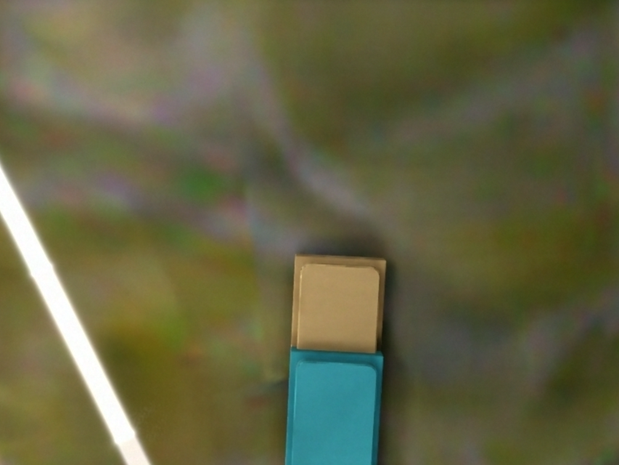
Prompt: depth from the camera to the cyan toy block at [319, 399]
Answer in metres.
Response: 0.095 meters.

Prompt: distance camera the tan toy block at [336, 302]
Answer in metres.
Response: 0.097 meters.

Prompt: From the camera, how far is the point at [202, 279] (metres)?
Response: 0.102 meters.

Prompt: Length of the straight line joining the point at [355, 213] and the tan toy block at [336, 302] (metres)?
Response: 0.016 meters.

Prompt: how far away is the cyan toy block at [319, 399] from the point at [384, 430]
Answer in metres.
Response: 0.017 meters.

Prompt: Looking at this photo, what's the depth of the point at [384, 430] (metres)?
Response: 0.104 meters.

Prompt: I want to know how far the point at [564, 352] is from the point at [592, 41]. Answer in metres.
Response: 0.054 meters.

